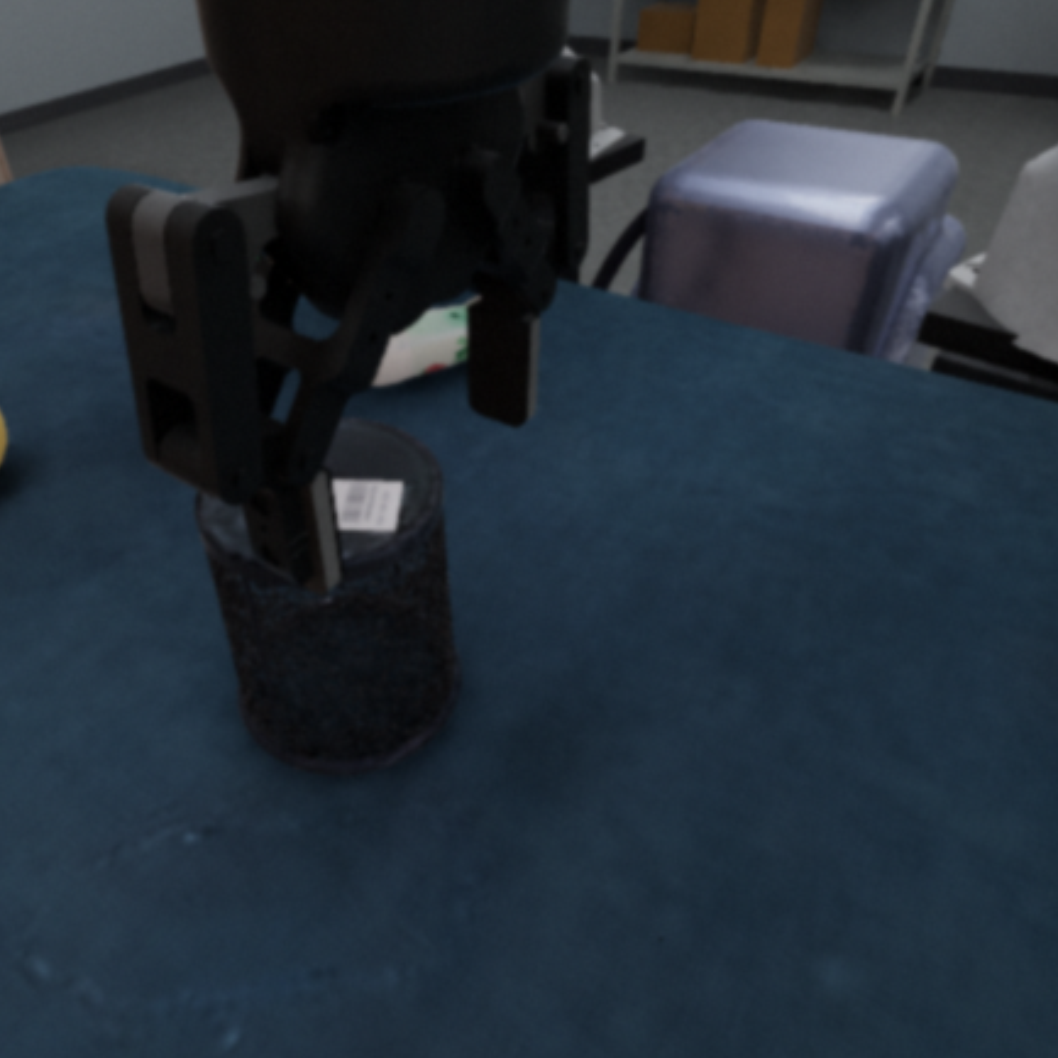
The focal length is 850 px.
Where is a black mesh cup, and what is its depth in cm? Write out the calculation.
Location: (362, 458)
Opposite edges: (225, 624), (447, 574)
Size in the image = √((447 − 225)² + (624 − 574)²) = 228 px
Physical size ≈ 7.7 cm
Distance = focal length × physical size / size in the image = 850 × 7.7 / 228 = 28.7 cm
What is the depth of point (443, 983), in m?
0.252
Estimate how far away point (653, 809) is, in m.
0.291
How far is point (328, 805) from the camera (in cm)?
30.0
